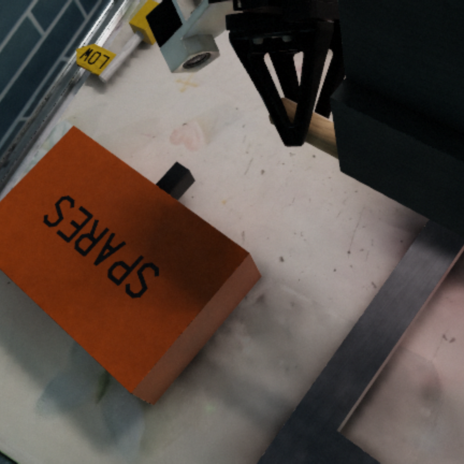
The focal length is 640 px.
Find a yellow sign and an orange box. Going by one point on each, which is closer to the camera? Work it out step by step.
Yellow sign: pixel (98, 58), depth ~ 68.4 cm
Orange box: pixel (141, 288), depth ~ 51.6 cm
Depths: 51.6 < 68.4
Answer: orange box
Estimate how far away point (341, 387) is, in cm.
48.4
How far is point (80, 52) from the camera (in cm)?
69.3
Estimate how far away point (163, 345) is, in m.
0.491
